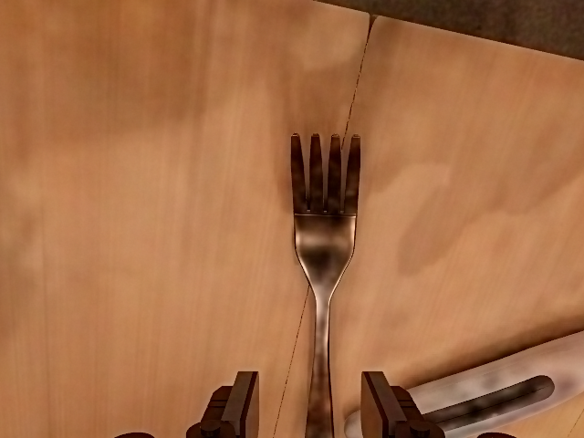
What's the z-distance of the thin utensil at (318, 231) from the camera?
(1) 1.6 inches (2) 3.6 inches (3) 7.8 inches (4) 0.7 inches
3
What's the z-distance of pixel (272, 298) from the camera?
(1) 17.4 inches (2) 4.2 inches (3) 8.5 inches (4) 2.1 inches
3
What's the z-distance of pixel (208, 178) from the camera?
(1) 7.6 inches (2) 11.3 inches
1
